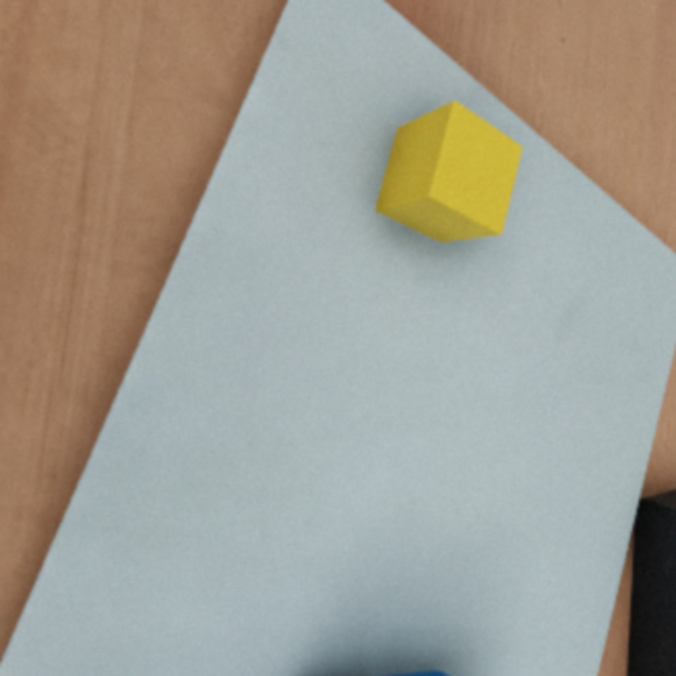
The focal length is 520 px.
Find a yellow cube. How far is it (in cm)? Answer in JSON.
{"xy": [453, 149], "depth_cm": 12.1}
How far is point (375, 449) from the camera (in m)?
0.141
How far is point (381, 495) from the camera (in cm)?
14.2
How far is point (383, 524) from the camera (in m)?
0.143
